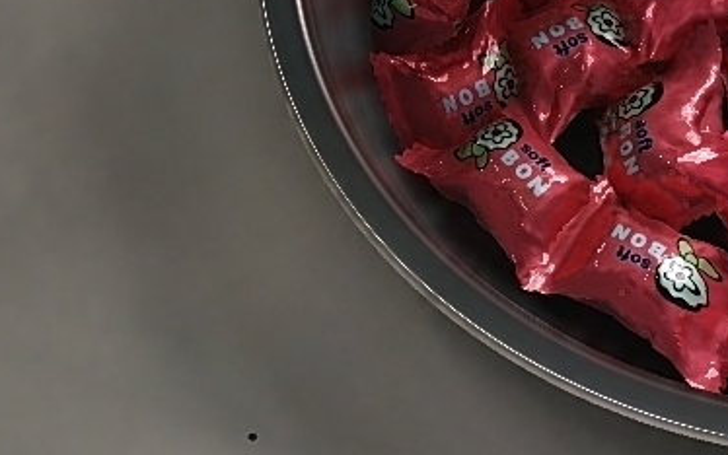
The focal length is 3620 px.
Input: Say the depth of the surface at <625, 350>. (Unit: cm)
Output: 68.5 centimetres
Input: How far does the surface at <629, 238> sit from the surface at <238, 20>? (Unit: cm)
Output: 10.2 centimetres
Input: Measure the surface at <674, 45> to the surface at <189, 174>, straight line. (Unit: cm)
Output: 9.8 centimetres
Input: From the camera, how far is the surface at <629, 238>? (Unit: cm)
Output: 67.8 centimetres
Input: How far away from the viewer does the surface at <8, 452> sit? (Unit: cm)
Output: 68.8 centimetres
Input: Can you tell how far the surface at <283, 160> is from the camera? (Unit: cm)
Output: 71.4 centimetres
